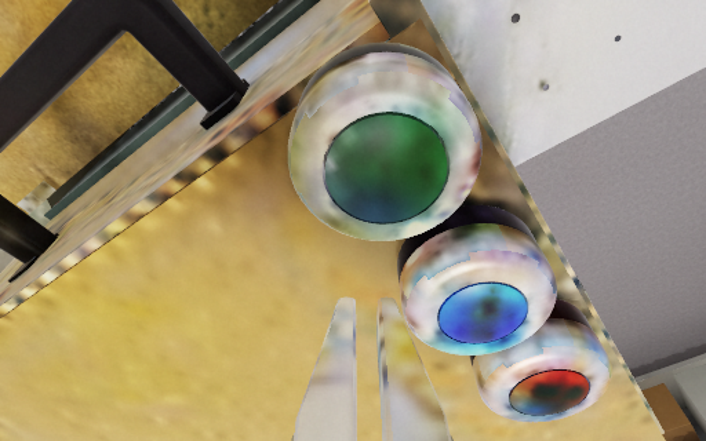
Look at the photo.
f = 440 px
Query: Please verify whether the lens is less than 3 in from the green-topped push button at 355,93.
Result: no
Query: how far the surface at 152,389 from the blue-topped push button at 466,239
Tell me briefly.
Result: It comes to 9.4 in.
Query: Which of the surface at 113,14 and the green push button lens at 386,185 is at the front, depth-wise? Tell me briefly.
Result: The green push button lens at 386,185, by the look of it.
